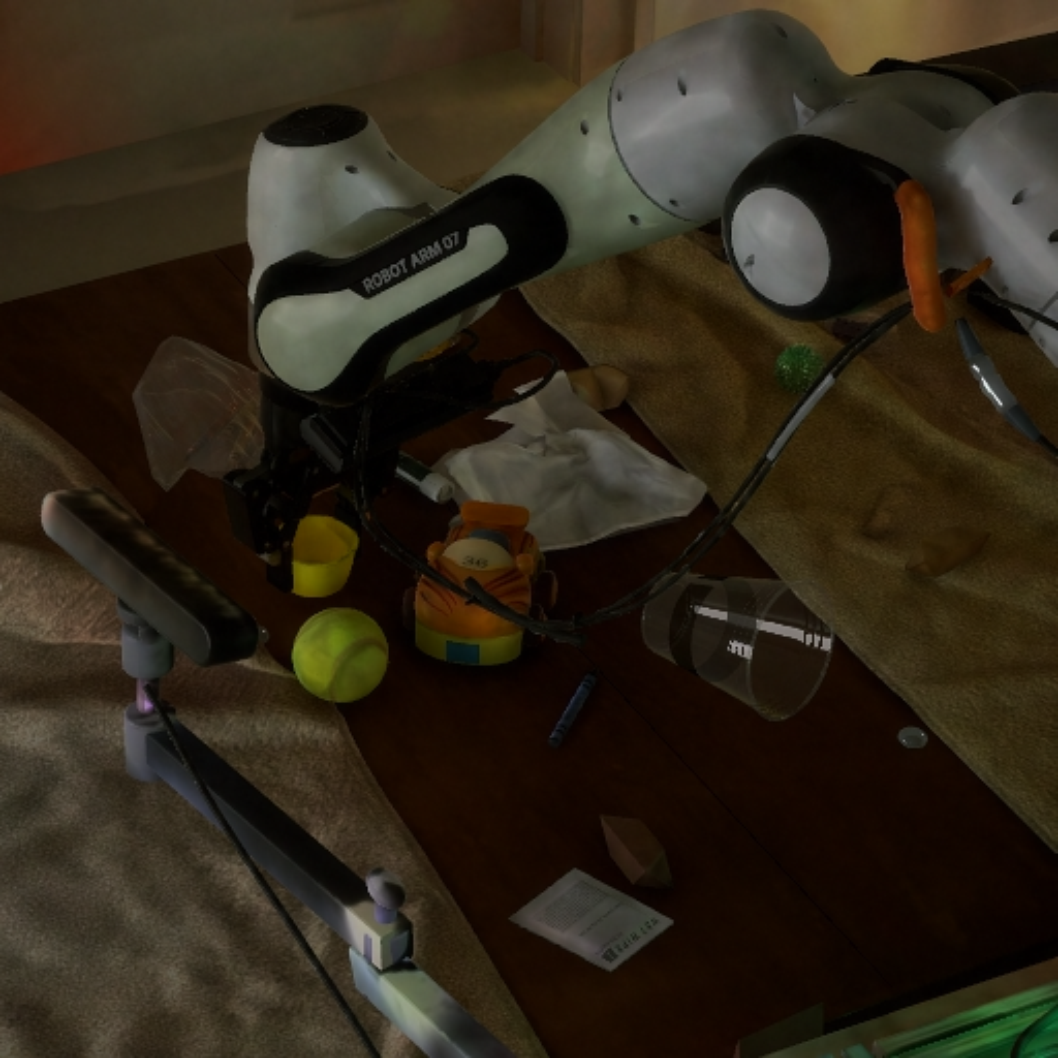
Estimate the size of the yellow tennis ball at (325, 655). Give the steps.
Physical size ≈ 6.4 cm
Edges: (291, 655), (387, 655)
Size in pixels = 387 − 291 = 96 px
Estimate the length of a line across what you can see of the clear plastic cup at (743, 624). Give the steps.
Physical size ≈ 8.2 cm
Edges: (709, 683), (770, 580)
Size in pixels = √((770 − 709)² + (683 − 580)²) = 120 px
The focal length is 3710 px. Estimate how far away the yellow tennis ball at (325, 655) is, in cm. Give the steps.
Depth = focal length × physical size ÷ size in pixels = 3710 × 6.4 ÷ 96 = 247.3 cm
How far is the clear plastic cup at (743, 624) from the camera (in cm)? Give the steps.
Depth = focal length × physical size ÷ size in pixels = 3710 × 8.2 ÷ 120 = 253.5 cm
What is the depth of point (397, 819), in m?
2.391
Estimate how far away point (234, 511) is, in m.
2.507
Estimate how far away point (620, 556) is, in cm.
264.9
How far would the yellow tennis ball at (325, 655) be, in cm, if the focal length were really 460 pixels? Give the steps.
Depth = focal length × physical size ÷ size in pixels = 460 × 6.4 ÷ 96 = 30.7 cm
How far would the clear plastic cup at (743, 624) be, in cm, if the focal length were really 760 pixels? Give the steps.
Depth = focal length × physical size ÷ size in pixels = 760 × 8.2 ÷ 120 = 51.9 cm
